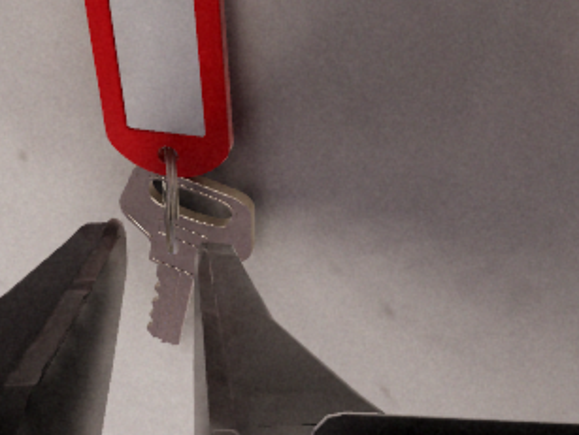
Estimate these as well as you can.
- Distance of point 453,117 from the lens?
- 132 mm
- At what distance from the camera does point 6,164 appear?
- 184 mm
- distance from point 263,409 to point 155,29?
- 74 mm
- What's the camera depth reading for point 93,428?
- 126 mm
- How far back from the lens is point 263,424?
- 78 mm
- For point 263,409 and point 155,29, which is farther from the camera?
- point 155,29
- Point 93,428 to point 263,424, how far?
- 54 mm
